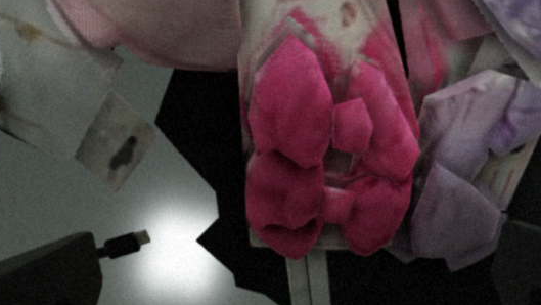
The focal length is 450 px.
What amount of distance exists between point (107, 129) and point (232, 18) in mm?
71

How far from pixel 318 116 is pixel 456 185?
0.08 meters

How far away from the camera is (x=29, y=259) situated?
76 mm

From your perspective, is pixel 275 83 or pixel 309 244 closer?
pixel 275 83

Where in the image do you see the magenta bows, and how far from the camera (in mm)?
(311, 165), 178 mm

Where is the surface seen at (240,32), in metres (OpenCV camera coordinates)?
(-0.011, -0.044, 0.170)

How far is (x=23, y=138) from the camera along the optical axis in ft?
0.62

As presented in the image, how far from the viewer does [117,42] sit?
0.17m

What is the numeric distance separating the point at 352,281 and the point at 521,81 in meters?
0.12

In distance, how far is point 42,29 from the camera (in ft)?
0.57

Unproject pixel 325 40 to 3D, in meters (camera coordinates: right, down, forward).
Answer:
(0.021, -0.043, 0.176)

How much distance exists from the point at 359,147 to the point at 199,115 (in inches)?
2.79

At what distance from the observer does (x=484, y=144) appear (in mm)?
197

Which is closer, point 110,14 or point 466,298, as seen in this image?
point 110,14

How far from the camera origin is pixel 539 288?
0.08 m

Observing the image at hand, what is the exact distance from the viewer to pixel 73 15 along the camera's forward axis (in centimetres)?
16.9

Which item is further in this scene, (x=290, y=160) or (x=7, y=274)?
(x=290, y=160)

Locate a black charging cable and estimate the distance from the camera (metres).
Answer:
(109, 248), 0.205 metres

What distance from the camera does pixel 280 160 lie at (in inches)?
7.23
